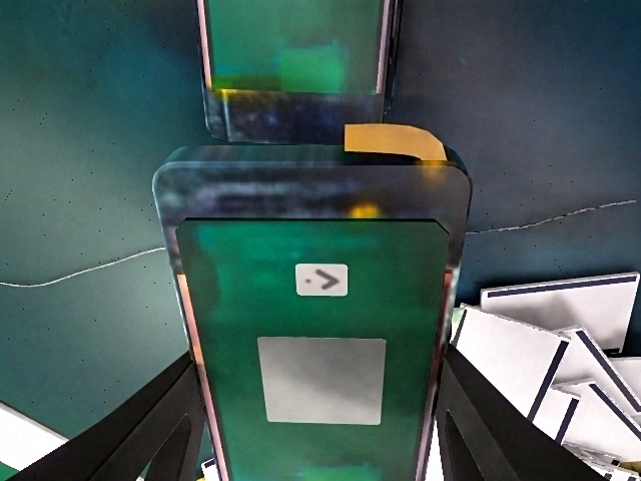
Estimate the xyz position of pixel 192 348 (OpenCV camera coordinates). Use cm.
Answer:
(-2.8, 2.3, 10.1)

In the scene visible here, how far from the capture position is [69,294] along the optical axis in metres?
0.222

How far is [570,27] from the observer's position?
0.490 ft

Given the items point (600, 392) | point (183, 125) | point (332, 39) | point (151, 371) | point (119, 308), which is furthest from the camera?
point (151, 371)

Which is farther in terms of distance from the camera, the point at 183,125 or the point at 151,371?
the point at 151,371

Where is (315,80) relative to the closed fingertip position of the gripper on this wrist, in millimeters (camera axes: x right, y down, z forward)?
(-1, -77, 24)

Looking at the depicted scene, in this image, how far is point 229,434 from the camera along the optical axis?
4.49 inches

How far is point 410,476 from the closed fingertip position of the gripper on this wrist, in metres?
0.039

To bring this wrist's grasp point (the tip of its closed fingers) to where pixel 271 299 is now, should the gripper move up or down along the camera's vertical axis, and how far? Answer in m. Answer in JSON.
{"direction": "up", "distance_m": 0.018}

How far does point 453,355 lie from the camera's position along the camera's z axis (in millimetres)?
98

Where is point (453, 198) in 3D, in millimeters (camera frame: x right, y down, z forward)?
(23, -7, 80)

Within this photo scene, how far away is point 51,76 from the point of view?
0.168 m

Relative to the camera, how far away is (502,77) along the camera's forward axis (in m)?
0.159

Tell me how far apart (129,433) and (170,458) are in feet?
0.090

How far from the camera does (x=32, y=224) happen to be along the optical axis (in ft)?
0.663

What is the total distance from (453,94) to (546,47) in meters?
0.032

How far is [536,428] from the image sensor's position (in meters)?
0.071

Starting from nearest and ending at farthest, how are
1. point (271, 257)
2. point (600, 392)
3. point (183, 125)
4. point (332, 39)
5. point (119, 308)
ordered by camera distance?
point (271, 257)
point (332, 39)
point (183, 125)
point (600, 392)
point (119, 308)

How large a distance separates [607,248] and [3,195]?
0.824 feet

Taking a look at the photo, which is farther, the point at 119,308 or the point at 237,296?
the point at 119,308

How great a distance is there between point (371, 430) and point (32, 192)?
16.9 centimetres

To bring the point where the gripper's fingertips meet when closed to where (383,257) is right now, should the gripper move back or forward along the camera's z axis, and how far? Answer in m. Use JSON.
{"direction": "back", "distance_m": 0.027}

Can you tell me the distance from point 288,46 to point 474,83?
68 mm

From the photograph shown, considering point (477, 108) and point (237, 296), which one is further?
point (477, 108)

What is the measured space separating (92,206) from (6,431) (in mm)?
178

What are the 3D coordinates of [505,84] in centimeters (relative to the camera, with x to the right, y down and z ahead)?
(6.3, -5.3, 16.0)

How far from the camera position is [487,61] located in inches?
6.15
